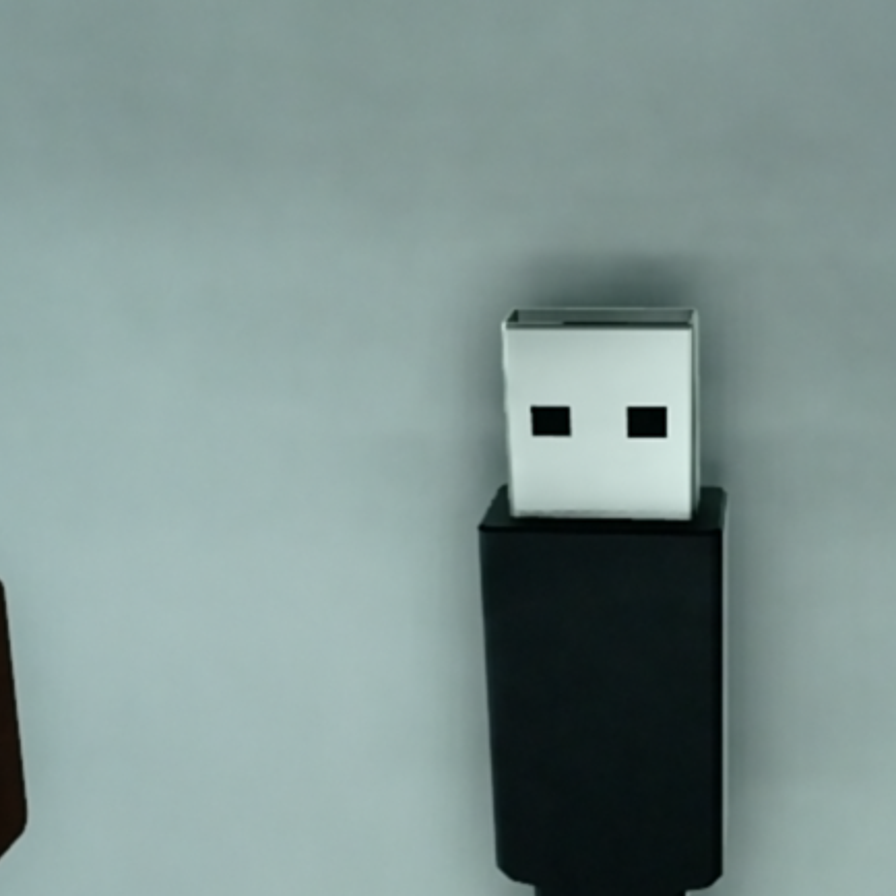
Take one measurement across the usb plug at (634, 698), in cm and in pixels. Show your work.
True size: about 1.6 cm
Endpoints: (487, 698), (726, 698)
Size in pixels = 726 - 487 = 239 px
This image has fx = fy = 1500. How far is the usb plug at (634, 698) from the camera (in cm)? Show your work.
Depth = focal length * true size / size in pixels = 1500 * 1.6 / 239 = 10.0 cm
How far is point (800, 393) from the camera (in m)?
0.102
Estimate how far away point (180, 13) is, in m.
0.096
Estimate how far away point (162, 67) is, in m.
0.097
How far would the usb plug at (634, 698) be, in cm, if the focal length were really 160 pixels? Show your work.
Depth = focal length * true size / size in pixels = 160 * 1.6 / 239 = 1.1 cm
